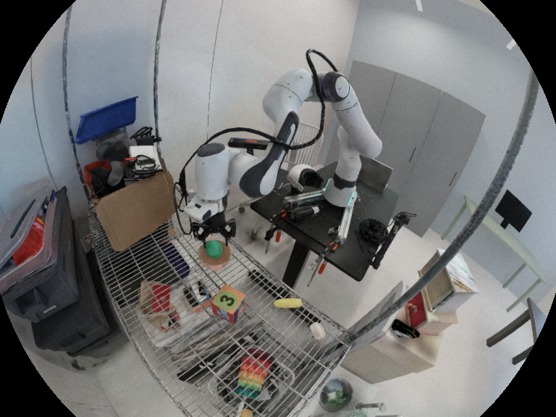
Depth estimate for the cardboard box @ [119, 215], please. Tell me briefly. Somewhere near 599 mm.
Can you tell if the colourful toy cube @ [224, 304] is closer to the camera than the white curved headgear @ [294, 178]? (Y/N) Y
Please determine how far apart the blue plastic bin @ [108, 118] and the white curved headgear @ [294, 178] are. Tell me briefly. Just about 942 mm.
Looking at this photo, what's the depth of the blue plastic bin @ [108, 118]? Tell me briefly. Maybe 612 mm.
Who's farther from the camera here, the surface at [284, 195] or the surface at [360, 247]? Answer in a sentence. My answer is the surface at [284, 195].
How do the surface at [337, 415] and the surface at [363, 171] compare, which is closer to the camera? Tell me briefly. The surface at [337, 415], by the look of it.
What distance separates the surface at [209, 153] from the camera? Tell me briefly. 437 mm.
